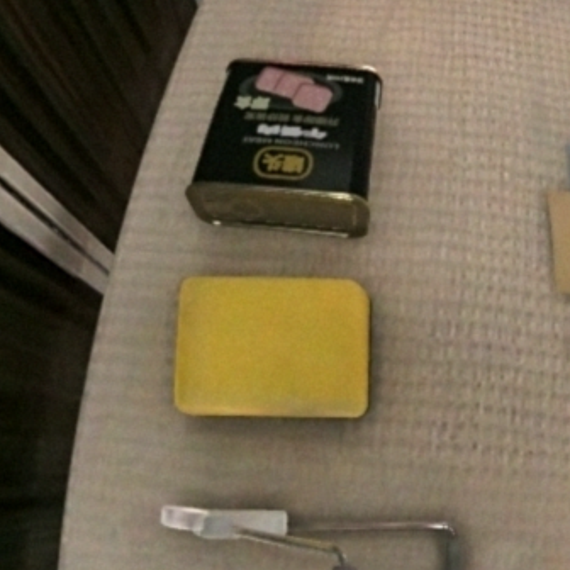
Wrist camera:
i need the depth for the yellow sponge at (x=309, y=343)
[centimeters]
27.0 centimeters
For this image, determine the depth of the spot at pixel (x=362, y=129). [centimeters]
28.6 centimeters
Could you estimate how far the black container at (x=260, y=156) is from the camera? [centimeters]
28.5 centimeters
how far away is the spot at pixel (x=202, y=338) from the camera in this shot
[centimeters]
27.4 centimeters
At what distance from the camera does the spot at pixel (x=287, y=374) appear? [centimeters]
26.5 centimeters
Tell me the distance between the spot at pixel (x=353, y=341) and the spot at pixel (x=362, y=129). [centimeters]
11.0 centimeters
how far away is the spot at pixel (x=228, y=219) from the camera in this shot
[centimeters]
32.1 centimeters
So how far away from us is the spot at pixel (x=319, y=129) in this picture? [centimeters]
28.7 centimeters
